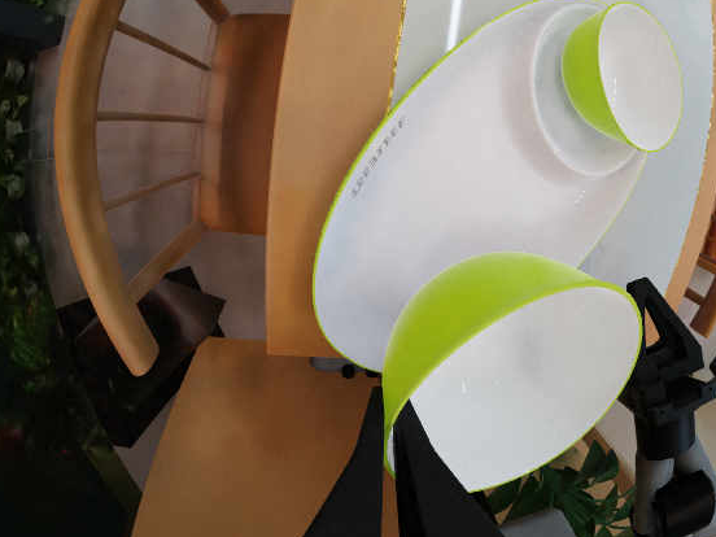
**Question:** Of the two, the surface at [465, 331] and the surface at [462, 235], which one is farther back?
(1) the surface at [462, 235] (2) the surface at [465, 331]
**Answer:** (1) the surface at [462, 235]

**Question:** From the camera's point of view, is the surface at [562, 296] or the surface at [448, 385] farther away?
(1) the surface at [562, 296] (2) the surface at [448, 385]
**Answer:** (2) the surface at [448, 385]

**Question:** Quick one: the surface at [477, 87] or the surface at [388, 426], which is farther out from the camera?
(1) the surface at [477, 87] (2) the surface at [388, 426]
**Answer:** (1) the surface at [477, 87]

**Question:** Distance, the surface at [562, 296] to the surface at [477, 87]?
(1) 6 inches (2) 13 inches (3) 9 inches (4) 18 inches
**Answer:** (1) 6 inches

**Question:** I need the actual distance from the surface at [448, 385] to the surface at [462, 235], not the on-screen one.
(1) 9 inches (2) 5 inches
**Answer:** (2) 5 inches

